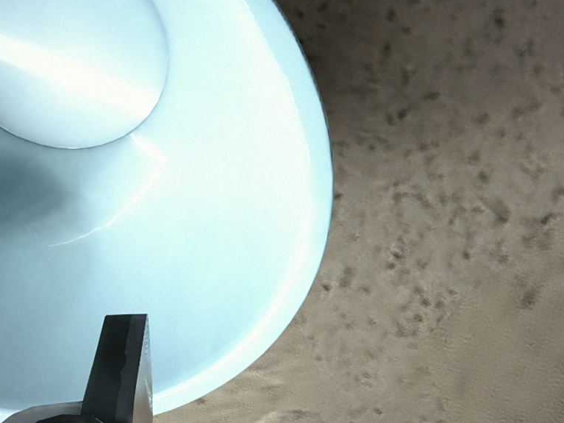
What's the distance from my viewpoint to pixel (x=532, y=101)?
29.4 centimetres.

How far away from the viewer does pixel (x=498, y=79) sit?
29.0 centimetres.

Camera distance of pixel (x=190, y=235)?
29.4 centimetres.

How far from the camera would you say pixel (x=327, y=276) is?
34.1 centimetres.

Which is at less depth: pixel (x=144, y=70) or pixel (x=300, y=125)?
Pixel (x=300, y=125).

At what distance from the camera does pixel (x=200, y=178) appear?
29.5 centimetres.

